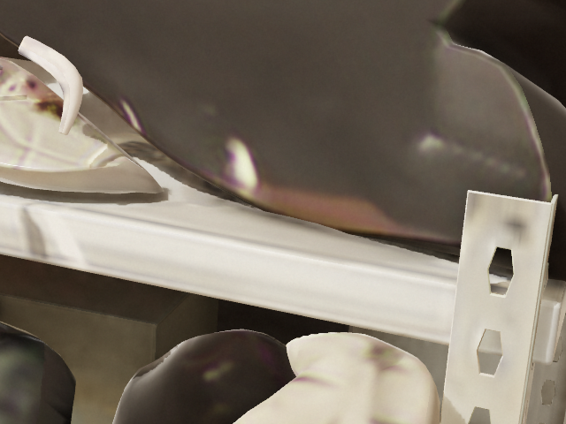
[request] The spot at pixel 3,96 to the spot at pixel 522,88, how far in centimeters? Round it.
[reply] Around 23 cm.
[request] The spot at pixel 206,70 to the spot at pixel 438,41, how far in centimeters? Round it.
[reply] Around 10 cm.
[request] The spot at pixel 413,198 to the spot at pixel 133,54, how far in centimeters? Round it.
[reply] Around 15 cm.
[request] i need the depth for the spot at pixel 3,96
(Unit: centimeters) Round it.
[reply] 47 cm or so.
[request] Distance of the spot at pixel 413,198 from the lens in centimeters? Round it.
[reply] Roughly 42 cm from the viewpoint.
[request] I'd like the distance from the camera to the spot at pixel 522,88. (Unit: centimeters) Round it.
[reply] 40 cm, roughly.
